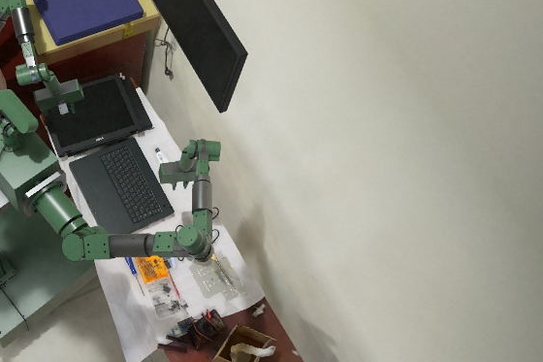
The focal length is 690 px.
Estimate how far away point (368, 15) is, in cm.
150.2
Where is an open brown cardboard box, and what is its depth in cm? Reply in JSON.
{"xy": [257, 343], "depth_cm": 233.0}
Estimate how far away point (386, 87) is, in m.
1.540
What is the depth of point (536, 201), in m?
1.258
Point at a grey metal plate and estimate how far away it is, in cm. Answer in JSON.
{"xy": [199, 278], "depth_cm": 241.2}
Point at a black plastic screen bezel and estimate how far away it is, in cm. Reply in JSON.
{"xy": [73, 148], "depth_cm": 253.9}
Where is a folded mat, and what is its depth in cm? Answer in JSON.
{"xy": [84, 3], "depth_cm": 255.8}
